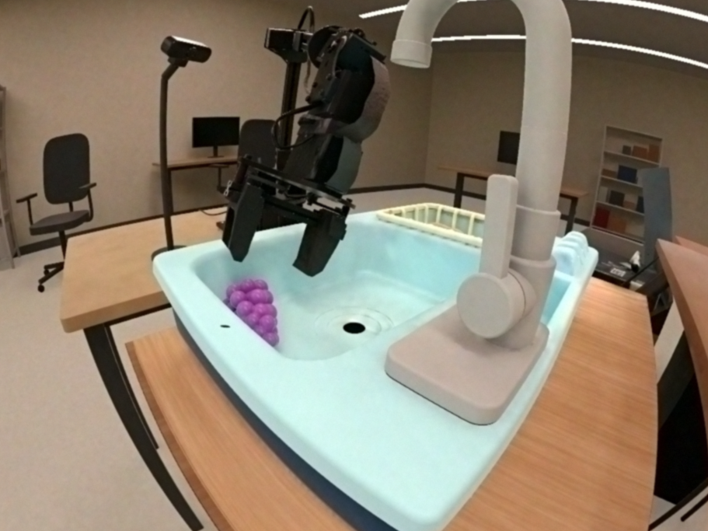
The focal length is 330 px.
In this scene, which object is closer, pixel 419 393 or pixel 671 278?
pixel 419 393

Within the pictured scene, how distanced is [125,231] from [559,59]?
33.35 inches

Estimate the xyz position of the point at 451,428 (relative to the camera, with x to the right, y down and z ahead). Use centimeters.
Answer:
(3.2, 5.4, 9.8)

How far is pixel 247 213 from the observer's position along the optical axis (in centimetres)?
20.5

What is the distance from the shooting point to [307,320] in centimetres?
27.1

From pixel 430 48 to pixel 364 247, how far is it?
0.242m

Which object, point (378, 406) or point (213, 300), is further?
point (213, 300)

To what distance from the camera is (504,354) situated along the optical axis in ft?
0.405

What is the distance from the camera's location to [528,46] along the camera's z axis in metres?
0.095

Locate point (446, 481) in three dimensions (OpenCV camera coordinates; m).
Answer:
(0.026, 0.061, 0.078)

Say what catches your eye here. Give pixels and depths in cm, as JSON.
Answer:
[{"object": "yellow dish rack", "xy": [430, 228], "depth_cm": 31.9}, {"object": "gray faucet", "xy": [506, 258], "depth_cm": 10.8}]

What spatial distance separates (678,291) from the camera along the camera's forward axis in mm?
191

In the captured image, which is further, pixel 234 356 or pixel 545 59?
pixel 234 356

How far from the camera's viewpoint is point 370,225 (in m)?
0.358

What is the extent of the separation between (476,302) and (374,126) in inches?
5.23

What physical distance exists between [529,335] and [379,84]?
0.173m

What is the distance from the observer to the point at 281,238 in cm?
29.2

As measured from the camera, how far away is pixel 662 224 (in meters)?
0.585
